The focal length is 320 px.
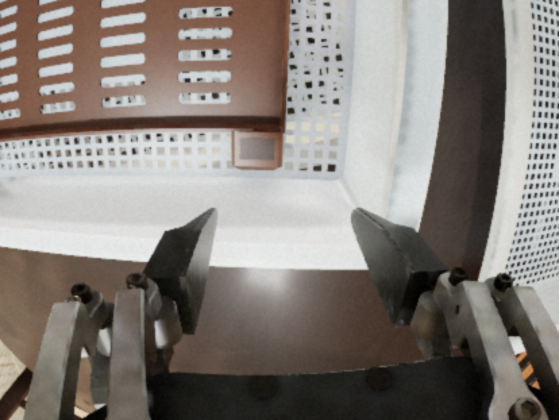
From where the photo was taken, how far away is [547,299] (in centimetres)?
29.9

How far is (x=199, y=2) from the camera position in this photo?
18.4 centimetres

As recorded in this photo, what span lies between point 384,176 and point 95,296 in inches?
6.09

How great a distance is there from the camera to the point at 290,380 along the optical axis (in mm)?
46

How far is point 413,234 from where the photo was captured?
10.0cm

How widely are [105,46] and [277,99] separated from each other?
13.6cm

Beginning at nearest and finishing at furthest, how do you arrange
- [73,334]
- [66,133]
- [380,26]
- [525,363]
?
[73,334] → [380,26] → [66,133] → [525,363]

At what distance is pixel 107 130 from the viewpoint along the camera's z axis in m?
0.197

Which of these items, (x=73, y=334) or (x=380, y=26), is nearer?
(x=73, y=334)

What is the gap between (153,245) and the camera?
183 millimetres

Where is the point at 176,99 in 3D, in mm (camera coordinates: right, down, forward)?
(-73, -78, 211)

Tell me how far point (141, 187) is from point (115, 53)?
102 millimetres

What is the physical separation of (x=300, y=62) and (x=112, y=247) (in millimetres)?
174

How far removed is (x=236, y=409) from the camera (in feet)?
0.133

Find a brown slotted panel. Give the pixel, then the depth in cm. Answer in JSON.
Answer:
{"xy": [161, 110], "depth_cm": 21.4}

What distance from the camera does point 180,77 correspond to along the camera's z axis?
0.208 m

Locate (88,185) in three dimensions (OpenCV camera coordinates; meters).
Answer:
(-0.150, -0.019, 0.223)

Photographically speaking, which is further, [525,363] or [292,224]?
[525,363]
